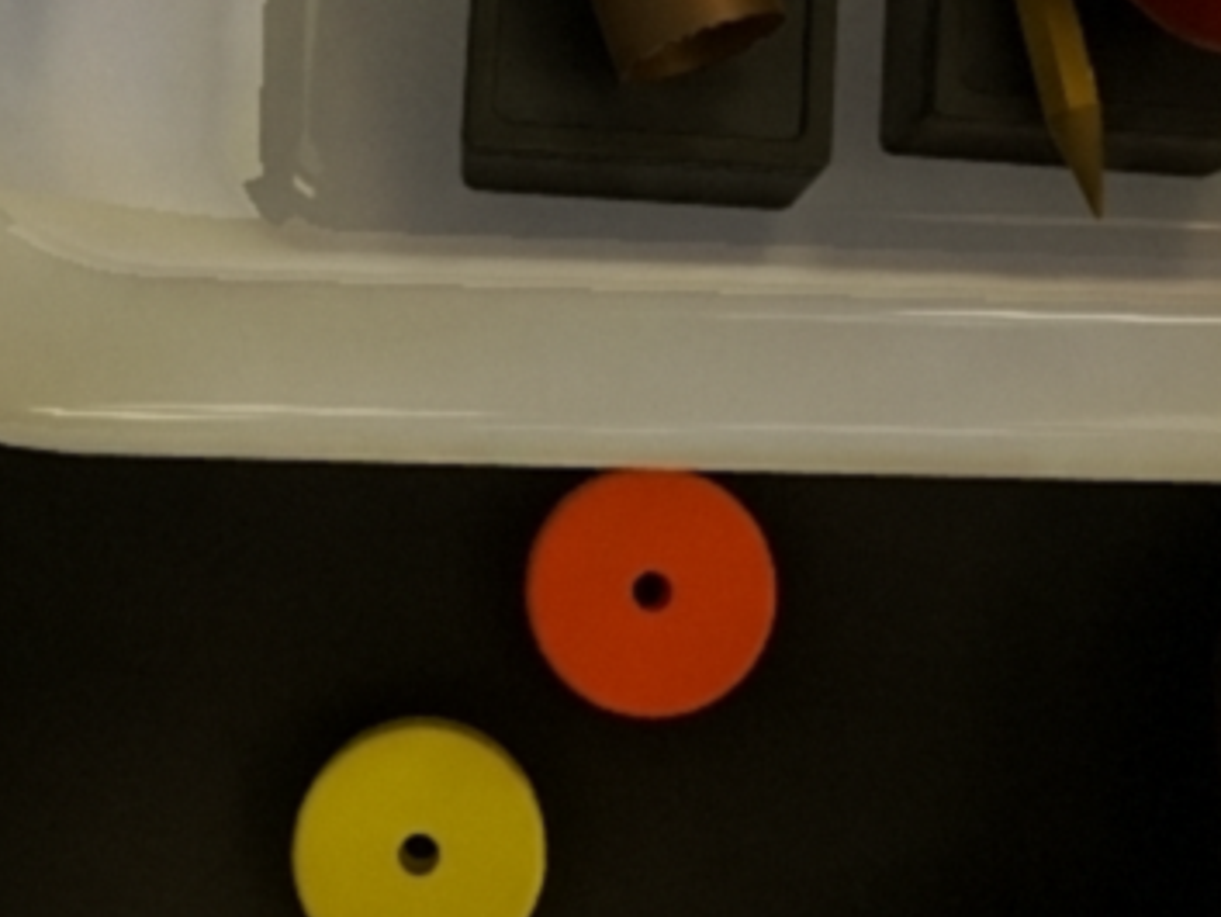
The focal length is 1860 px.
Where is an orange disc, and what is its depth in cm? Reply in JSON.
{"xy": [572, 555], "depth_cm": 25.2}
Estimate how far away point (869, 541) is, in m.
0.264
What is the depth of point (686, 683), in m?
0.251
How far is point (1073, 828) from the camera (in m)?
0.261
